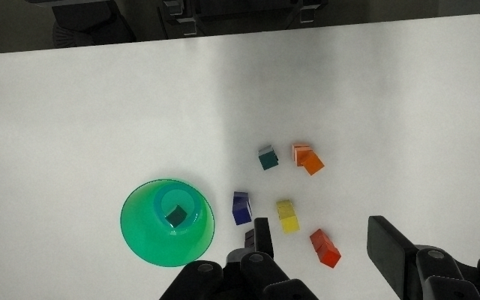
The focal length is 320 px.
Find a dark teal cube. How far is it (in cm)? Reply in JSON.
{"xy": [269, 156], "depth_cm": 51.4}
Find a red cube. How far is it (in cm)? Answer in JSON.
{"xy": [327, 256], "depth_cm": 52.2}
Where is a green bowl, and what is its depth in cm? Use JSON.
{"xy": [196, 238], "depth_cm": 56.7}
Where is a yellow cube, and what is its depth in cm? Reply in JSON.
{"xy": [292, 220], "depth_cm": 51.0}
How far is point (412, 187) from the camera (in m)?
0.575
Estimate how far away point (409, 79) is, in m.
0.534
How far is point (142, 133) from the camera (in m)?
0.563
